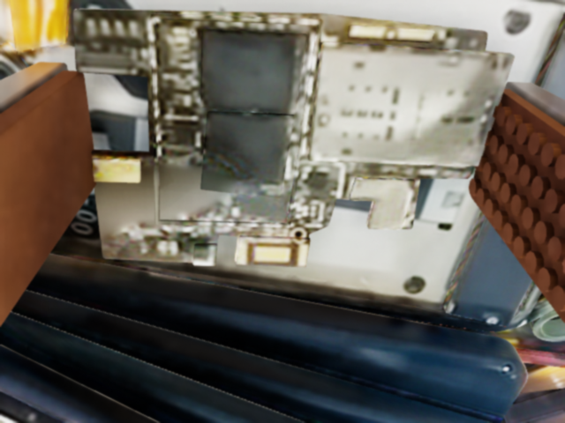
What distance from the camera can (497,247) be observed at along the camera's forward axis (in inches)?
4.46

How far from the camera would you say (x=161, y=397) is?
0.305ft

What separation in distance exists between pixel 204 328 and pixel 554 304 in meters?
0.068

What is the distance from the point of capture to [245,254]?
0.332ft

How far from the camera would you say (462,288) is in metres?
0.118

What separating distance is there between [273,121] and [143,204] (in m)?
0.029

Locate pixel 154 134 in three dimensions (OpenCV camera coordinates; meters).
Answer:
(-0.021, -0.013, 0.087)

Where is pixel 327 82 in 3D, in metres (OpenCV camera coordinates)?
(0.007, -0.020, 0.083)

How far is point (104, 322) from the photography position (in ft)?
0.326

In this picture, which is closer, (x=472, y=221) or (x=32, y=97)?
(x=32, y=97)

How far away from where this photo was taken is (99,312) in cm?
10.1

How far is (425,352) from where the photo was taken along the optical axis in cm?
11.5

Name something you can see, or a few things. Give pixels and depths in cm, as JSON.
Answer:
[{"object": "small circuit board", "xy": [227, 123], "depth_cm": 8.7}]

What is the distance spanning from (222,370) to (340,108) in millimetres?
54

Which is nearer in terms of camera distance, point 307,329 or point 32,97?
point 32,97

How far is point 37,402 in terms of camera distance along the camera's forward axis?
0.258 feet

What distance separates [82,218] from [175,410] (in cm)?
4.4

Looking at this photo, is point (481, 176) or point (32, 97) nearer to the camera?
point (32, 97)
